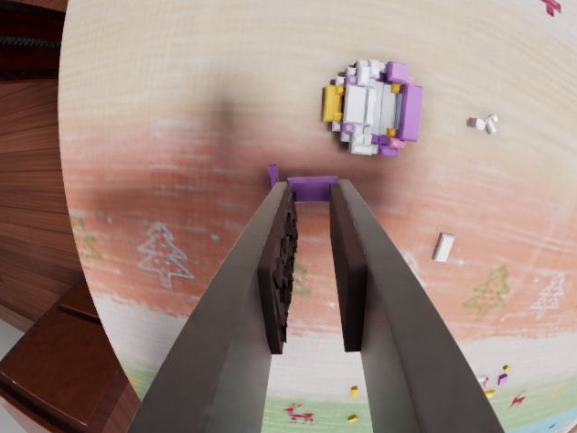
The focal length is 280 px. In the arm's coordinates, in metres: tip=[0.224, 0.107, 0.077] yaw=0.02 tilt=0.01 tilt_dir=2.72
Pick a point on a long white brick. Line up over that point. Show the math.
Long white brick: pixel (443, 237)
Going straight down, the gripper lands at: (314, 182)
Gap right in the image ≈ 0.068 m
Gap up in the image ≈ -0.029 m
Image right, in the arm's axes = (cos(yaw), sin(yaw)) = (cos(0.02), sin(0.02)) = (1.000, 0.020)
Image up, in the arm's axes = (-sin(yaw), cos(yaw)) = (-0.020, 1.000)
Move = gap right × image right + gap up × image up = 0.068 × (1.000, 0.020) + (-0.029) × (-0.020, 1.000) = (0.069, -0.028) m
New position = tip + move = (0.224, 0.107) + (0.069, -0.028) = (0.293, 0.079) m
Length of the move = √(0.069² + (-0.028)²) = 0.074 m
Already lined up (within 0.02 m)? 0.074 ≥ 0.02, so no
